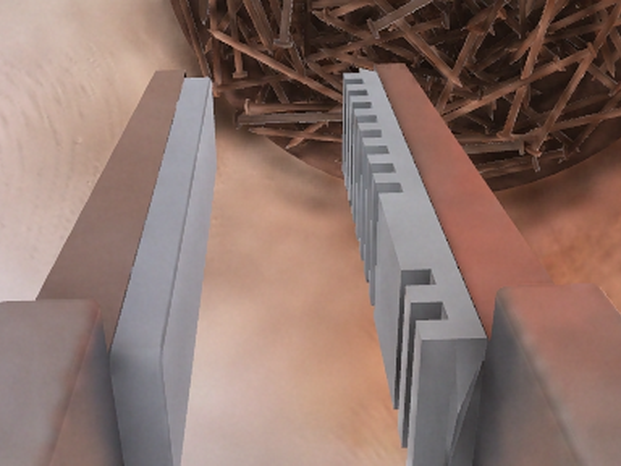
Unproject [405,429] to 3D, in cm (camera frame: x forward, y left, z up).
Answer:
(5.7, -0.6, -1.3)

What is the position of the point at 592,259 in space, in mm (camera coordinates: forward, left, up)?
(255, -86, -8)

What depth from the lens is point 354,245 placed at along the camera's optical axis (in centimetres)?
28.6

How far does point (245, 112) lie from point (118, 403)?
9.66 inches

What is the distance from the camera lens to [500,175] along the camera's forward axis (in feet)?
0.933

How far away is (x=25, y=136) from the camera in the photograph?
0.219 m

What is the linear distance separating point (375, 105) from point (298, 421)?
152mm

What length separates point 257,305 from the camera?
0.248m

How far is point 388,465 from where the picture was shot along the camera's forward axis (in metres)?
0.215

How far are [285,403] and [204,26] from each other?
13.4 centimetres

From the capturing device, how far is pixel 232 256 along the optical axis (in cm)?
25.8

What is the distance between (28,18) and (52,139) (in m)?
0.034

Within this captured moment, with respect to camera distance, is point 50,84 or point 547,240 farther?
point 547,240

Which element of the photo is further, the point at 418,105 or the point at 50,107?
the point at 50,107

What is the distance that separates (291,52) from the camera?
268 mm

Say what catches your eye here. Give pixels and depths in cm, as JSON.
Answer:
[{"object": "loose nail", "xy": [405, 12], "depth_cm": 25.2}]

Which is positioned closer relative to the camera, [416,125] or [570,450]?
[570,450]

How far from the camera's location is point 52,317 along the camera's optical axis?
0.043 metres
